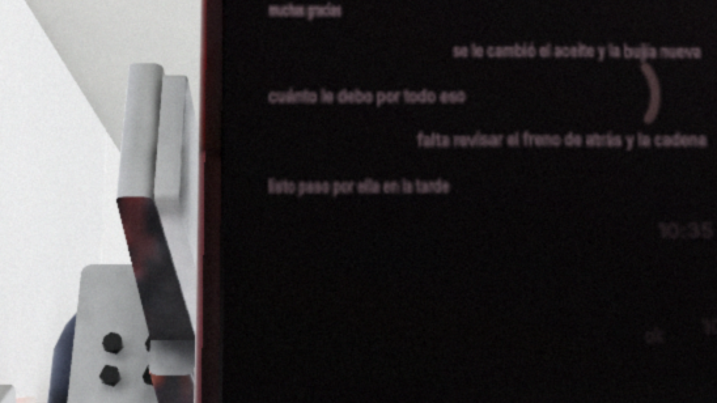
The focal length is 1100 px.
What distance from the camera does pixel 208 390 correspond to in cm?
12.1

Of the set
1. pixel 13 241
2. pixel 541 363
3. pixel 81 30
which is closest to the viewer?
pixel 541 363

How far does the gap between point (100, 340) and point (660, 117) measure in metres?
0.12

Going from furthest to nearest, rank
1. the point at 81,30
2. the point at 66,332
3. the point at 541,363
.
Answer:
1. the point at 81,30
2. the point at 66,332
3. the point at 541,363

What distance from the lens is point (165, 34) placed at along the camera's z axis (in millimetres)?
831

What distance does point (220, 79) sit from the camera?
0.421 feet

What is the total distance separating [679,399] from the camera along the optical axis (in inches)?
4.88

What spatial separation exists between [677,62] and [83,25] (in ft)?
2.40

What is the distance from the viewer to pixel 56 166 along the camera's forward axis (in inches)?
31.79

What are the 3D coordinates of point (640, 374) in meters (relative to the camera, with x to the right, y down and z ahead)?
(0.032, 0.020, 0.124)

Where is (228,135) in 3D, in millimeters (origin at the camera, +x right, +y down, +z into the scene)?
(-15, -8, 128)

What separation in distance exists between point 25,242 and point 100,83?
0.25 metres

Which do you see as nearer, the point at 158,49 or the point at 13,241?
the point at 13,241

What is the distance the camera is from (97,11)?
0.79m

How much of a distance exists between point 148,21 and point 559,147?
71.2 cm

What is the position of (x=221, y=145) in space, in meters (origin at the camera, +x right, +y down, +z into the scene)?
(-0.016, -0.006, 0.127)

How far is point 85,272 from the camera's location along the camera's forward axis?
8.39 inches

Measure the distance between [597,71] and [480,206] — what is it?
0.02 meters

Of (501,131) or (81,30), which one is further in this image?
(81,30)

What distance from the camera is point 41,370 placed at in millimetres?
757

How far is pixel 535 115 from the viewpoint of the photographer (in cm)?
13.0

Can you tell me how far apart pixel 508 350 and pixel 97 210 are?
0.86 meters

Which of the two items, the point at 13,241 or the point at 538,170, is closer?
the point at 538,170
